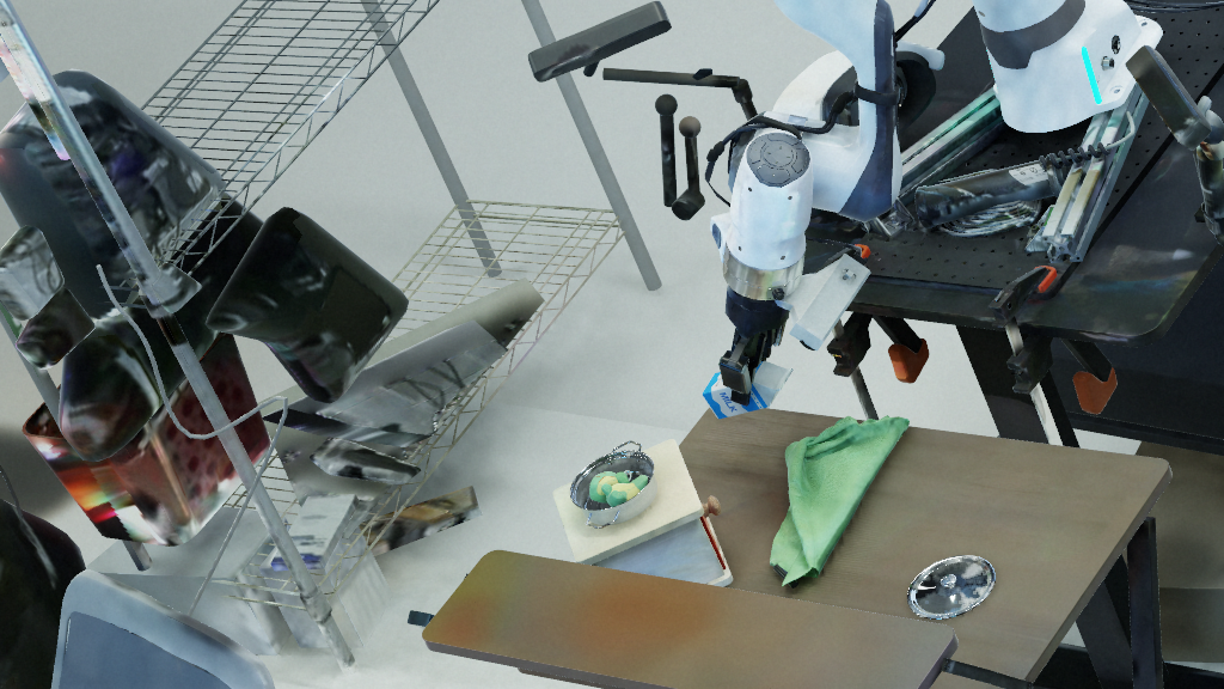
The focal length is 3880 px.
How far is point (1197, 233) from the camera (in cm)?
440.6
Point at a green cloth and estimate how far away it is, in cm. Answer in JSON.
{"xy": [819, 493], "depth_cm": 434.8}
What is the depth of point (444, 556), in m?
5.79
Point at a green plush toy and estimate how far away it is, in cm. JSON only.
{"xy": [610, 481], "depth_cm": 428.1}
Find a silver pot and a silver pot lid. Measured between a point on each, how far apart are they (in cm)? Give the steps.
Silver pot: pixel (634, 458), depth: about 431.8 cm
Silver pot lid: pixel (966, 590), depth: about 413.8 cm
Gap in the image plane: about 37.8 cm
Depth gap = 431.8 - 413.8 = 18.0 cm
Distance = sqrt(gap in the image plane^2 + depth gap^2) = sqrt(37.8^2 + 18.0^2) = 41.9 cm
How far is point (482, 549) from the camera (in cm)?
577.3
